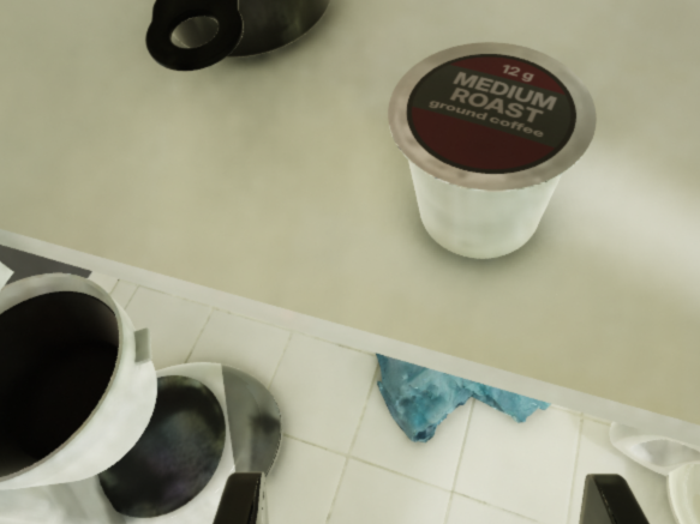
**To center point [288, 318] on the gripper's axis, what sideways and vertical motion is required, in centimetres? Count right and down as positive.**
-3.6, -1.1

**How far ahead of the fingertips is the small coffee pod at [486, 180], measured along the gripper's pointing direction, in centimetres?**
2.5

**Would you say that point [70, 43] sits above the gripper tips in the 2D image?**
Yes

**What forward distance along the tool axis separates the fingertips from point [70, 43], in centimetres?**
15.3

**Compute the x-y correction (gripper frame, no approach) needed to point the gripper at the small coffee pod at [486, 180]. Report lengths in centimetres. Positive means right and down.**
+1.5, -6.1

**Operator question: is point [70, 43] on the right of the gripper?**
No

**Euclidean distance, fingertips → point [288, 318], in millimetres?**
65

